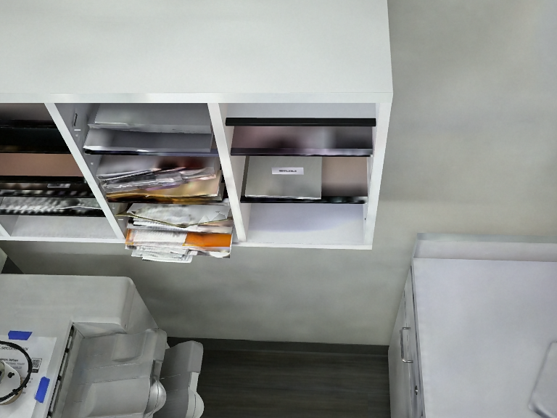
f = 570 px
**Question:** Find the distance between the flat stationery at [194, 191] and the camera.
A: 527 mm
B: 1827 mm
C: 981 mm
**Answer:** C

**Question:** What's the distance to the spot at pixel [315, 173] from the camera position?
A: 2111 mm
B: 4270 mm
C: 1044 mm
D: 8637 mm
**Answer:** C

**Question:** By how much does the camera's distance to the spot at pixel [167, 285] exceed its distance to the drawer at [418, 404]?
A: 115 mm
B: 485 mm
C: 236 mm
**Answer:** B

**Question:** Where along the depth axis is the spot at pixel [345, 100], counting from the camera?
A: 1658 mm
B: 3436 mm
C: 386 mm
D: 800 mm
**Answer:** D

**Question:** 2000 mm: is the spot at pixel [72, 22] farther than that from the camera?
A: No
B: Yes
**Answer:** A

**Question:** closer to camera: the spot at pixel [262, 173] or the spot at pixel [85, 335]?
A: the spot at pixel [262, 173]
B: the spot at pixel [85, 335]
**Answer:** A

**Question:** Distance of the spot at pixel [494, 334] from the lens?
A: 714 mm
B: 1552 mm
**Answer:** B

